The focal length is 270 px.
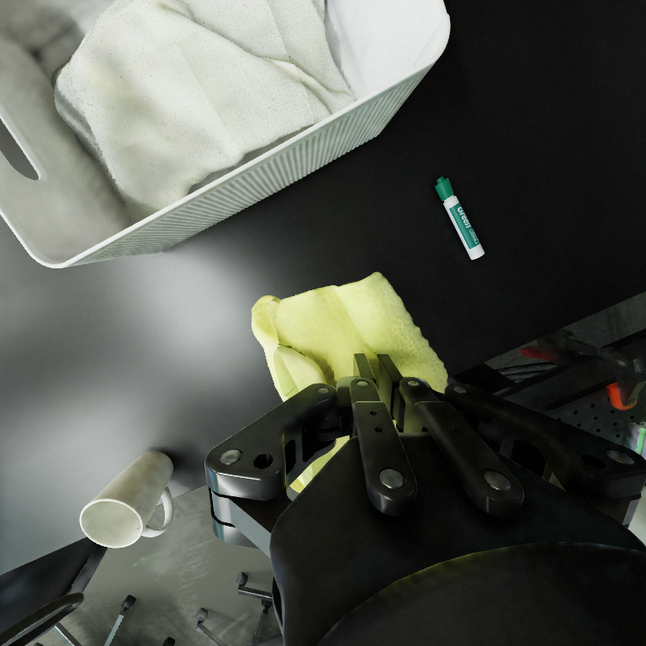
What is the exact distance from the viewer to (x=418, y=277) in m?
0.409

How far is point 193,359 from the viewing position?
43.2 centimetres

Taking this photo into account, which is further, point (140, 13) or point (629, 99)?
point (629, 99)

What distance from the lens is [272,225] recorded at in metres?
0.388

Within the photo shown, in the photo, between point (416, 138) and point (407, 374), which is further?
point (416, 138)

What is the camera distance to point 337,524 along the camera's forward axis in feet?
0.205

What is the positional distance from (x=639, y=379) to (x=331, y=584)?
49.8 cm

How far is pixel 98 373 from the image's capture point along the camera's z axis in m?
0.434

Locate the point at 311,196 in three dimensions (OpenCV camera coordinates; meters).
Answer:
(-0.016, -0.175, 0.380)

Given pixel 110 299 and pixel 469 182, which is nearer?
pixel 469 182

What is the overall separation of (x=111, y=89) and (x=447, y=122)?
1.240 feet

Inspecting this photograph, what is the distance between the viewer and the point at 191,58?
0.264m

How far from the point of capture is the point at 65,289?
40.3cm

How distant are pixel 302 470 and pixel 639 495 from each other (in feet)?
0.336

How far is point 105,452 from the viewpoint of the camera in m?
0.467

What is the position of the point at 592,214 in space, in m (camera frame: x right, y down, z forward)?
(0.387, -0.155, 0.394)

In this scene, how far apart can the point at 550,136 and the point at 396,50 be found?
25.9 centimetres
